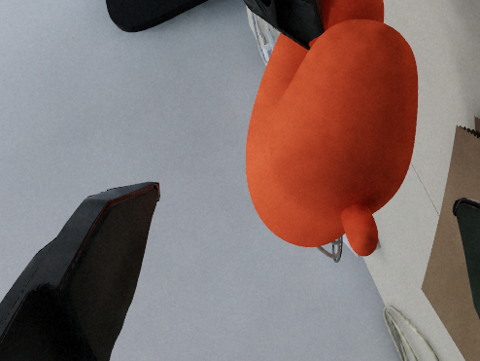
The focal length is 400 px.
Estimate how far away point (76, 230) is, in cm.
6.8
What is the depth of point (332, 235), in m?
0.135
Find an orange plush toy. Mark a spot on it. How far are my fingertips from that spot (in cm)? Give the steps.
Where the fingertips would meet: at (310, 202), depth ≈ 10.7 cm
Orange plush toy: at (355, 80), depth ≈ 9.6 cm
Forward = object depth - fingertip depth = 9.6 - 10.7 = -1.1 cm
Right of the fingertips ≈ 1.0 cm
Down from the fingertips ≈ -3.2 cm
Distance = √(forward² + right² + down²) = √((-1.1)² + 1.0² + (-3.2)²) = 3.5 cm
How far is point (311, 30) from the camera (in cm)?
13.4
